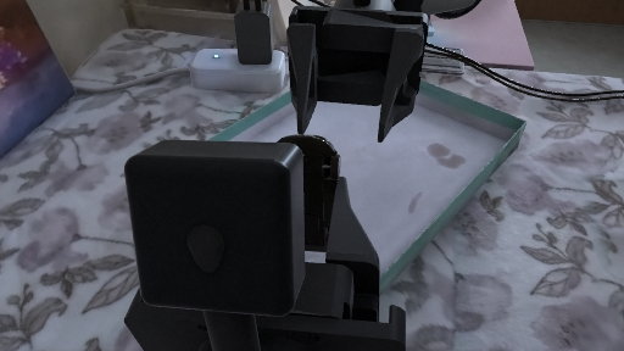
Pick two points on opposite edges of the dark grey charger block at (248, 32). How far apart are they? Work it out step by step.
Real span: about 4.6 cm
Edge pixels: (235, 33), (272, 31)
Span in the image = sqrt((272 - 235)^2 + (33 - 31)^2) = 37 px
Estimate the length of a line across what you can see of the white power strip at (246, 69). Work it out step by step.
Real span: about 12.2 cm
Edge pixels: (189, 68), (285, 71)
Span in the image = sqrt((285 - 189)^2 + (71 - 68)^2) = 96 px
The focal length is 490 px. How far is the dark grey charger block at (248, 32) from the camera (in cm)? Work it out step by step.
Distance from the camera = focal length * real span / span in the image = 490 * 4.6 / 37 = 60.9 cm
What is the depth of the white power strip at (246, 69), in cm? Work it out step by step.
Distance from the camera = focal length * real span / span in the image = 490 * 12.2 / 96 = 62.3 cm
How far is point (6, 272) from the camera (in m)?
0.424
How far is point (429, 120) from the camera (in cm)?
58.2
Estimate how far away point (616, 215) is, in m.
0.468
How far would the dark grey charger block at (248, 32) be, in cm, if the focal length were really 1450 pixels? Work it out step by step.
Distance from the camera = focal length * real span / span in the image = 1450 * 4.6 / 37 = 180.3 cm
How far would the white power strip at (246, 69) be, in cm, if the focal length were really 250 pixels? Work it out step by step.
Distance from the camera = focal length * real span / span in the image = 250 * 12.2 / 96 = 31.8 cm
